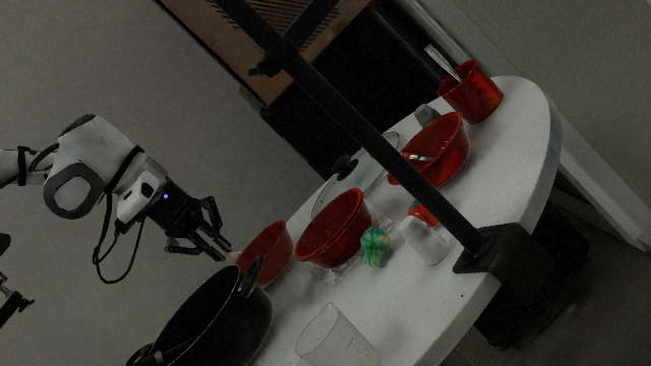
the white shaker at (428, 245) aperture needed (centimeters) ... 4
larger camera distance the crumpled sheet at (333, 279) or the white shaker at (428, 245) ... crumpled sheet
longest extent of the white shaker at (428, 245) (centimeters) ... 8
the red cup at (475, 99) distance to camera (centimeters) ... 149
sensor-to-green broccoli toy distance (centimeters) ... 138
